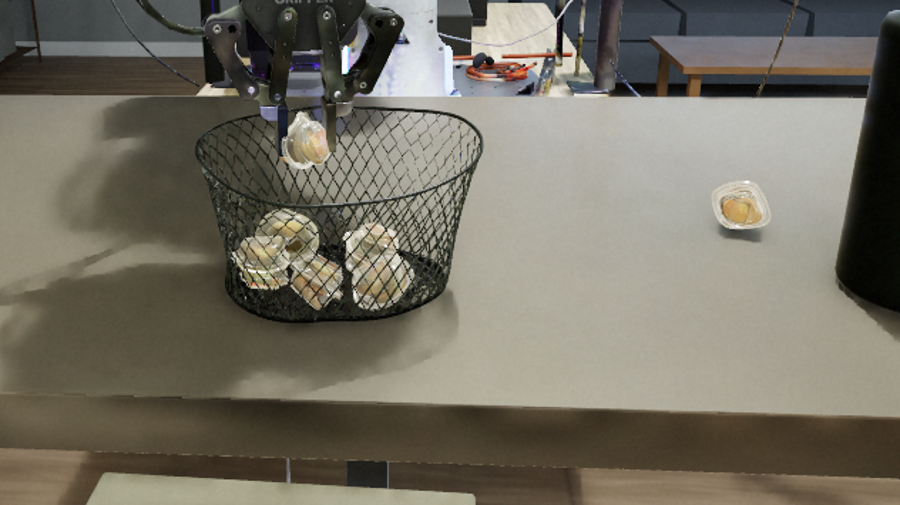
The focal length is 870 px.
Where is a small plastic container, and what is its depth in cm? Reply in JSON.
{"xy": [746, 211], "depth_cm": 68.7}
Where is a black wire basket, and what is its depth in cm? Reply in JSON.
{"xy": [207, 172], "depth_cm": 55.3}
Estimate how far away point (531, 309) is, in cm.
59.4
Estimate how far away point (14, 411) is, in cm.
51.7
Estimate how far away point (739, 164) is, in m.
0.851
